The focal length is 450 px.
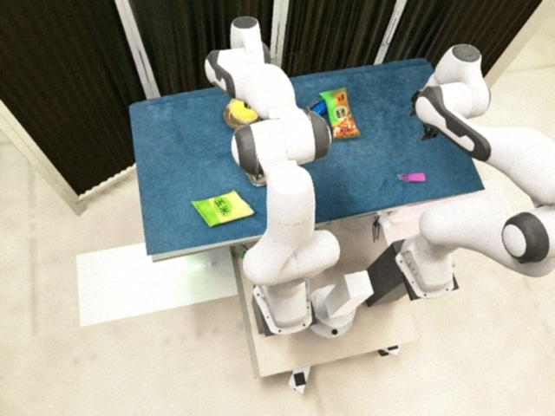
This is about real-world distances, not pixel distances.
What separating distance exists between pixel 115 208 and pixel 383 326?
143.8 centimetres

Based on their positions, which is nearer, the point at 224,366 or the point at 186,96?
the point at 186,96

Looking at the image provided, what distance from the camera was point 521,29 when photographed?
1.965 metres

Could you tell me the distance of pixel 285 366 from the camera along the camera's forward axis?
1893mm

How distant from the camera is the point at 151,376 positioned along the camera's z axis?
202.3cm

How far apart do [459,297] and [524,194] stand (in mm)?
753

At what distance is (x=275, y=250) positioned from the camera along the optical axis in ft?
3.520

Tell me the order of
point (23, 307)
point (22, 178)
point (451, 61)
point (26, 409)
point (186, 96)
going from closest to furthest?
point (451, 61) < point (186, 96) < point (26, 409) < point (23, 307) < point (22, 178)

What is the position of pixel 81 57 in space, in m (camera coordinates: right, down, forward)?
(-0.678, -0.520, 1.559)

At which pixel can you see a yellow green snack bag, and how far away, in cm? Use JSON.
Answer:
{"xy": [222, 210], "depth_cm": 155.3}

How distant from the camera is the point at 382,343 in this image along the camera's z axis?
1959 mm

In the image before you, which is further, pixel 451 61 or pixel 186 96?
pixel 186 96

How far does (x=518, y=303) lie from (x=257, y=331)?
4.415 feet

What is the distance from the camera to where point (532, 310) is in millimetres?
2273

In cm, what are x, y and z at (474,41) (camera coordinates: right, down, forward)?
(89.5, -75.7, 204.8)

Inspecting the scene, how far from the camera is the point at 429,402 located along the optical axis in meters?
2.068

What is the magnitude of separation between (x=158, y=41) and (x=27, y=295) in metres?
1.336

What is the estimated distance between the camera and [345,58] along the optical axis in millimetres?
2118
